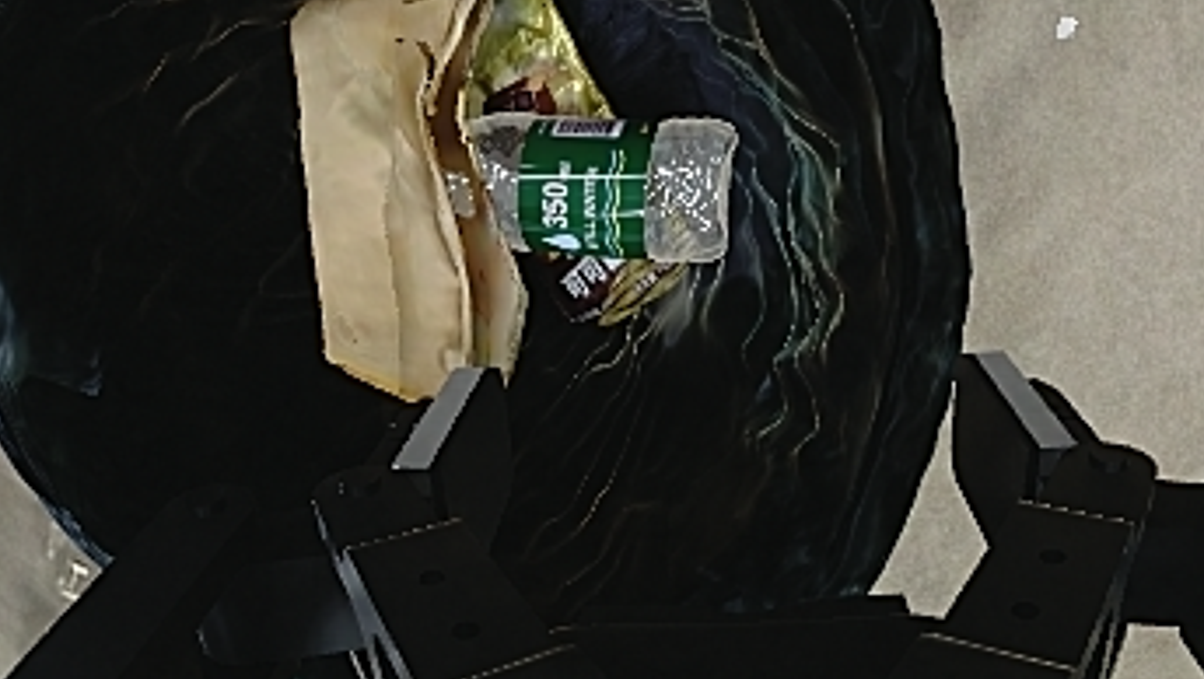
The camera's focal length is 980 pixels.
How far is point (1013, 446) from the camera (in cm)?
12.2
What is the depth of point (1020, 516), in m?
0.089
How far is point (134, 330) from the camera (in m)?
0.271
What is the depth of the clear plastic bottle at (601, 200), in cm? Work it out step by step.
Real size ≈ 5.7 cm
Edges: (599, 258), (604, 119)
Apparent size = √((604 - 599)² + (258 - 119)²) = 139 px
Depth = focal length · real size / apparent size = 980 · 5.7 / 139 = 40.2 cm
